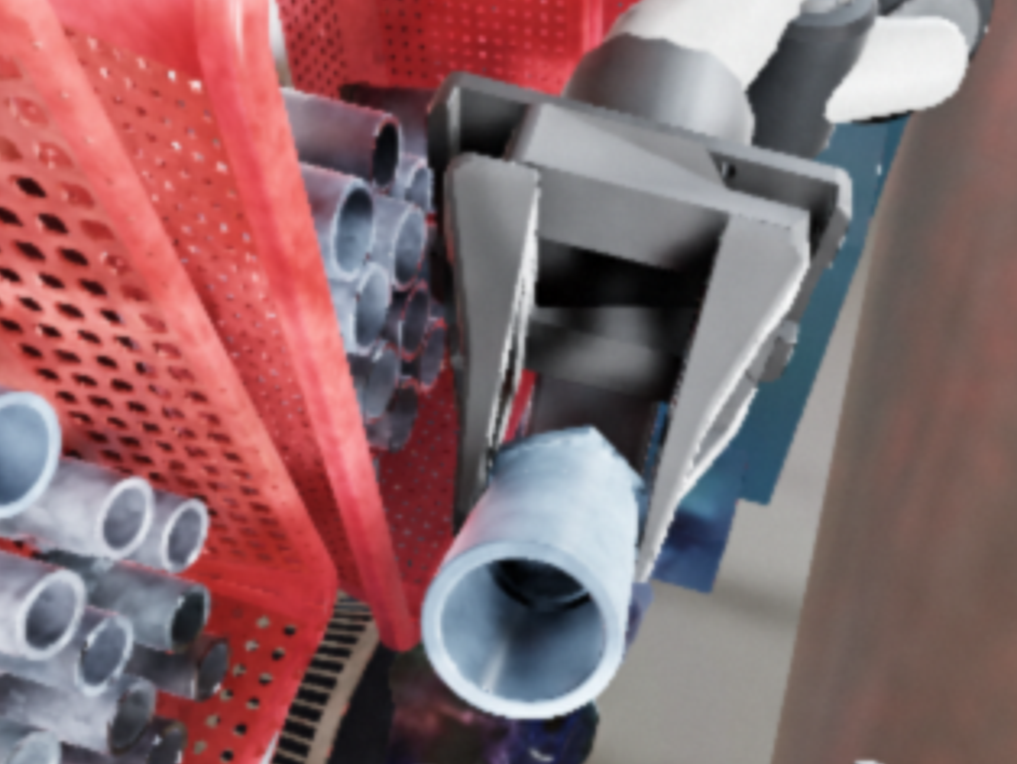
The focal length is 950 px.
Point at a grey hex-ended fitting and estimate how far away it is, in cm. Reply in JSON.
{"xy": [510, 600], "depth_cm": 18.9}
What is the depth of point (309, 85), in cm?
44.1
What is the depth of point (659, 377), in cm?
25.8
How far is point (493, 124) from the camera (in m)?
0.225
